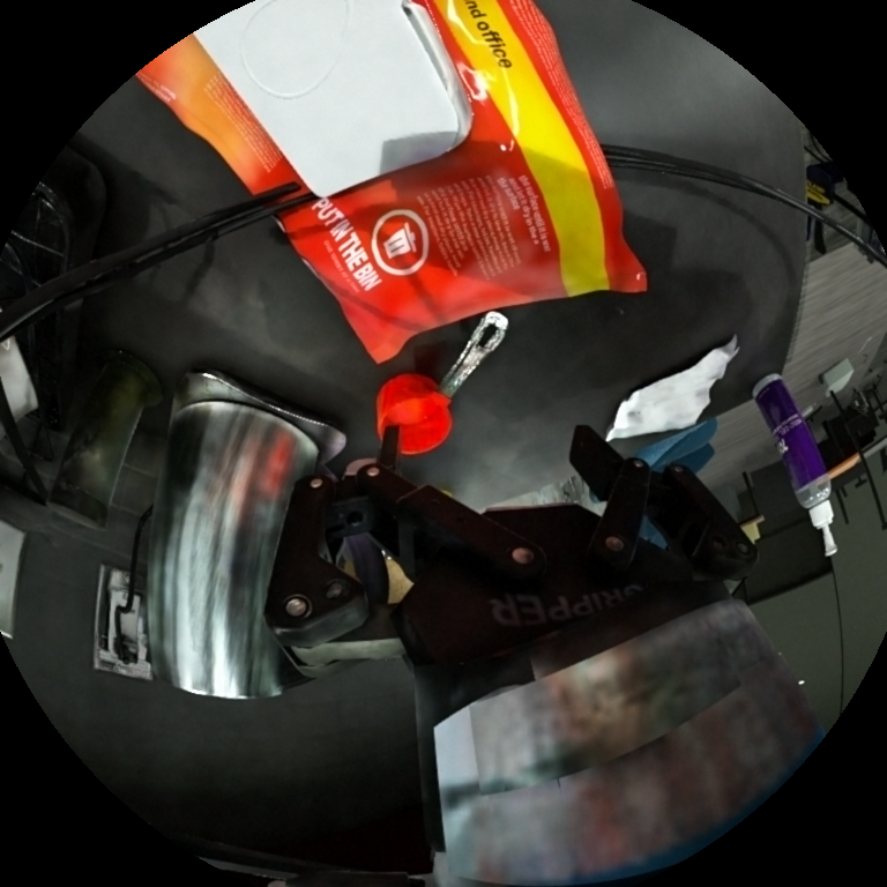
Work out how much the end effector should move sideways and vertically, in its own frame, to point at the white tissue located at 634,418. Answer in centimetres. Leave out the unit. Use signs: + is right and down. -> [18.2, 4.6]
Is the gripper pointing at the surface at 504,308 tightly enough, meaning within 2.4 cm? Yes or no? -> no
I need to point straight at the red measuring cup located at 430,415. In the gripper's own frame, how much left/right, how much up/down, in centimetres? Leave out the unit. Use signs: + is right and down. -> [-2.5, 3.5]
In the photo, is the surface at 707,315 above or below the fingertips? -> above
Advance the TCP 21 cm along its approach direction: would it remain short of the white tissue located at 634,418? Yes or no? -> no
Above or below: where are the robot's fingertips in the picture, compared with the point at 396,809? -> above
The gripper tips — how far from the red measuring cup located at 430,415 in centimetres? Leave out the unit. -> 10.9
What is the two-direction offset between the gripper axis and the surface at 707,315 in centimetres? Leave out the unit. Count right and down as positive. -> [18.9, -7.2]
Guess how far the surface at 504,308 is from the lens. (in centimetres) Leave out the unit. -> 19.5
